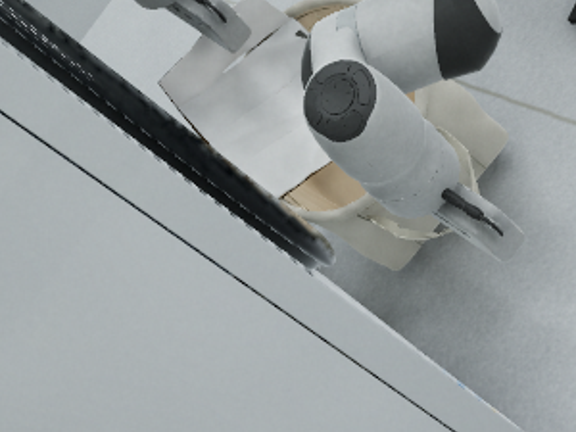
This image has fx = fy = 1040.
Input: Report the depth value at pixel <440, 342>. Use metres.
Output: 1.26 m
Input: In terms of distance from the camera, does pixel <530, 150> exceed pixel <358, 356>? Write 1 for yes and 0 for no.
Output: 1
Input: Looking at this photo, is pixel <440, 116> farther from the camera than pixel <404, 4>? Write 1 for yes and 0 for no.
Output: 1
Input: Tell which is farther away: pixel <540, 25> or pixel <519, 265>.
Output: pixel <540, 25>
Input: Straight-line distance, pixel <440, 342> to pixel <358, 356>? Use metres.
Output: 0.38 m
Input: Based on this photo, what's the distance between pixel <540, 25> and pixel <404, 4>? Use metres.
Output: 0.59 m
